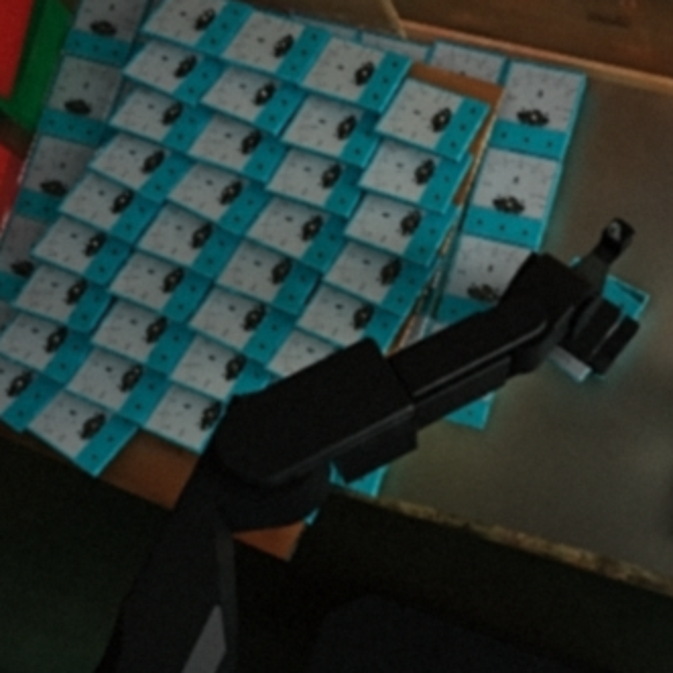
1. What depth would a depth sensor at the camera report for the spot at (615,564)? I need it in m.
Depth: 1.10 m.
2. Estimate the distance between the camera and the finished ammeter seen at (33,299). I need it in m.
The depth is 1.29 m.
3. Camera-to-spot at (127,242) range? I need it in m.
1.27 m or so.
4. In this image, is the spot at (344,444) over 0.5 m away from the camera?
Yes.
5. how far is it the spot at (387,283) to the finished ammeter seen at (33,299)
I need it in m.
Estimated: 0.45 m.
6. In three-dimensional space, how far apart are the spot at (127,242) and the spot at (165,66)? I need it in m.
Roughly 0.24 m in a straight line.
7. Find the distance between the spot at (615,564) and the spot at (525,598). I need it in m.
They're about 0.76 m apart.
